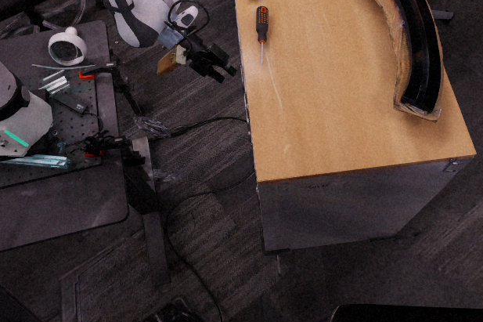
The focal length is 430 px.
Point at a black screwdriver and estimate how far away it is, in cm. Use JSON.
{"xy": [260, 25], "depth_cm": 101.9}
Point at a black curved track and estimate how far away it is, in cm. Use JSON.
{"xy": [416, 78], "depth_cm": 89.1}
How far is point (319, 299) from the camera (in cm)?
159.3
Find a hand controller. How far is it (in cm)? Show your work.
Pixel: (70, 44)
Edge pixels: (57, 33), (77, 63)
Span in the image = √((77 − 57)² + (63 − 33)²) = 36 px
Physical span ≈ 9.0 cm
Depth = focal length × physical span / span in the image = 430 × 9.0 / 36 = 107.5 cm
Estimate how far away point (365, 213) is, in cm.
120.3
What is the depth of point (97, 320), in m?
1.58
